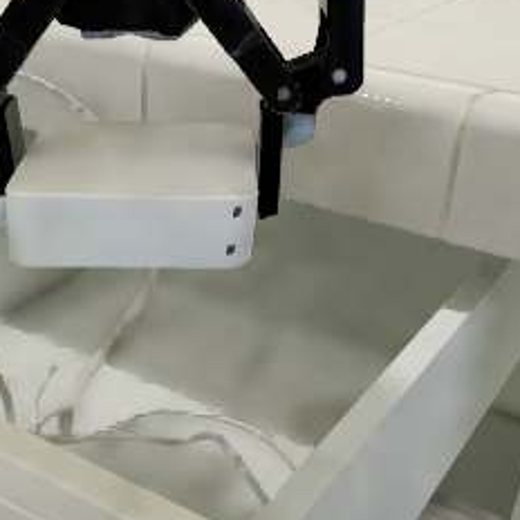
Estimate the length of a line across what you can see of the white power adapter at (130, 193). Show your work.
True span ≈ 7.7 cm
Edges: (6, 192), (257, 196)
Span in pixels = √((257 - 6)² + (196 - 192)²) = 251 px
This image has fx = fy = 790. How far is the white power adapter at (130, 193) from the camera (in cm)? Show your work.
Distance = focal length · true span / span in pixels = 790 · 7.7 / 251 = 24.2 cm
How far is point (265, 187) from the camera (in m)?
0.277
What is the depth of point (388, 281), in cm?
56.6
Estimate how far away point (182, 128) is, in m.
0.304
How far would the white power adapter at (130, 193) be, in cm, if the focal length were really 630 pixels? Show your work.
Distance = focal length · true span / span in pixels = 630 · 7.7 / 251 = 19.3 cm
